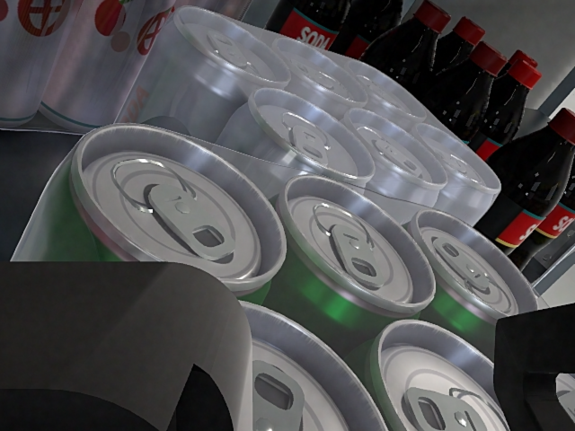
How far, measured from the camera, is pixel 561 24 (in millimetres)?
1456

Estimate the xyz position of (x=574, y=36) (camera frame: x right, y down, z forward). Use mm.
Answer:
(745, -465, 1603)

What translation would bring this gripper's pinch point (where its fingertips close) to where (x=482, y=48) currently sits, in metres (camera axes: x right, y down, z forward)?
(0.155, -0.155, 0.352)

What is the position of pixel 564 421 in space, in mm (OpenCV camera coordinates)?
(46, 34, 102)

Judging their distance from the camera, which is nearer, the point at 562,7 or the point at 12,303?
the point at 12,303

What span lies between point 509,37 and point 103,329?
1394mm

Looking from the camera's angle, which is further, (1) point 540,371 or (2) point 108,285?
(1) point 540,371

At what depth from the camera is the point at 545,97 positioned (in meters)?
1.867

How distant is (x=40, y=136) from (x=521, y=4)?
1.083 metres

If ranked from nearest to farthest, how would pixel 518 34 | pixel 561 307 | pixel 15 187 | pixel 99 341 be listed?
pixel 99 341, pixel 561 307, pixel 15 187, pixel 518 34

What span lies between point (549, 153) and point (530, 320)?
0.358 metres

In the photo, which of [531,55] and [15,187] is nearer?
[15,187]

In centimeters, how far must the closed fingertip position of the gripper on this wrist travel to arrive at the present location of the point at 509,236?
36.5

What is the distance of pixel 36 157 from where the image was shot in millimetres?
354

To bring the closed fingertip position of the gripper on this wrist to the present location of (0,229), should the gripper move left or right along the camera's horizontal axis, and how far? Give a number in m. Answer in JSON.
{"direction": "left", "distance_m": 0.133}

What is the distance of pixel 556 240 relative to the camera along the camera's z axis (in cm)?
70.0

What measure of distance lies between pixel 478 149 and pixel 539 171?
0.140 meters

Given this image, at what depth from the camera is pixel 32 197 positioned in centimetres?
32.6

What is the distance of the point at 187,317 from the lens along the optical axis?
0.108ft

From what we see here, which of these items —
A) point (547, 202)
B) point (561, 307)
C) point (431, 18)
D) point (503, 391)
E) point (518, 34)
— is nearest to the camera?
point (561, 307)

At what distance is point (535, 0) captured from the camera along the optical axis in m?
1.234

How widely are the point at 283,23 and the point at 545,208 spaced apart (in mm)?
268

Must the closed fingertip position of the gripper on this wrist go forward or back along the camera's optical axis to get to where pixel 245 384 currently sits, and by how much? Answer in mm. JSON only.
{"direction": "back", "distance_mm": 84}

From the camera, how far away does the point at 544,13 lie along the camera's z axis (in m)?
1.319

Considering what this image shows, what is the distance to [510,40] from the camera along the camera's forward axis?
1304 mm

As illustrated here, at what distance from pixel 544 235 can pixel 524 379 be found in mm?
460

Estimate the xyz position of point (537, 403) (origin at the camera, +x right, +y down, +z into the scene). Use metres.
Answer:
(0.043, 0.032, 0.105)
